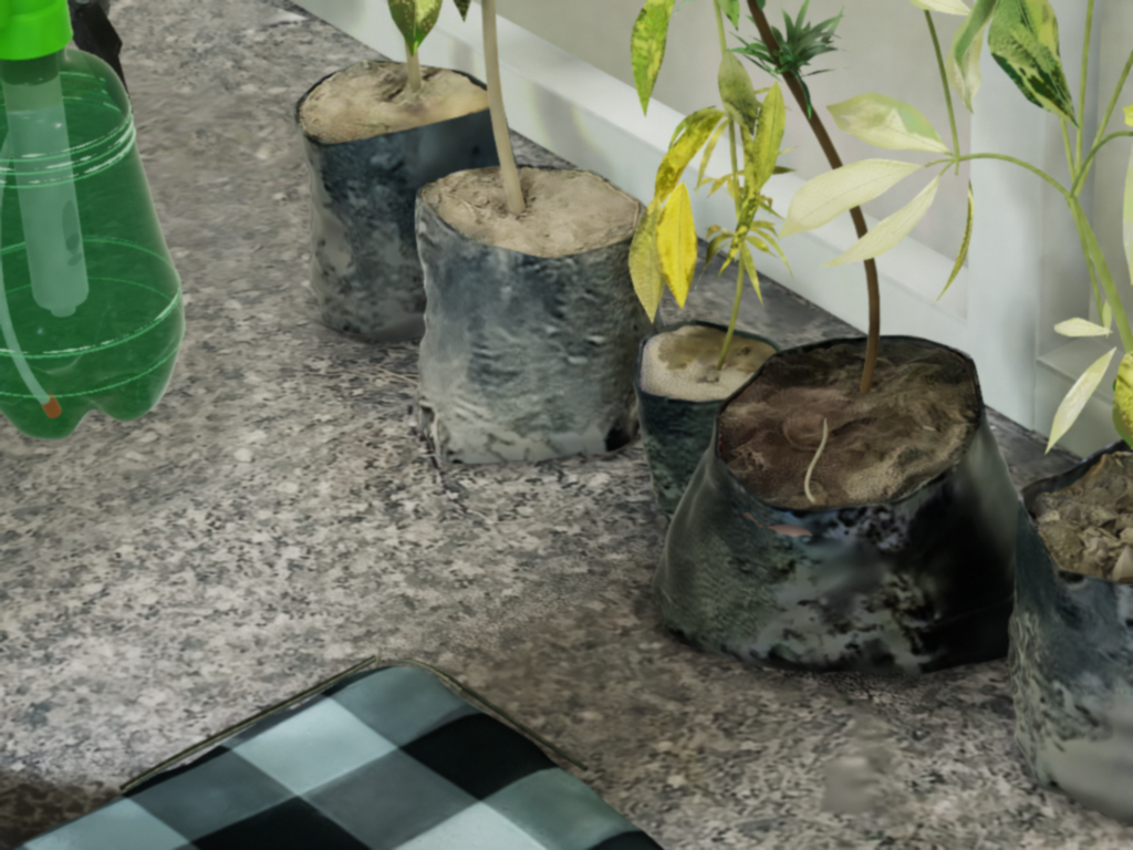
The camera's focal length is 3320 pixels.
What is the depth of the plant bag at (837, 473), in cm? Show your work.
Real size ≈ 15.1 cm
Edges: (829, 672), (843, 336)
Size in pixels = √((843 - 829)² + (672 - 336)²) = 336 px
Depth = focal length × real size / size in pixels = 3320 × 15.1 / 336 = 149.2 cm
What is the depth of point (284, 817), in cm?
130.9
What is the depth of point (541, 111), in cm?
185.2
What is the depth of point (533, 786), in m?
1.318
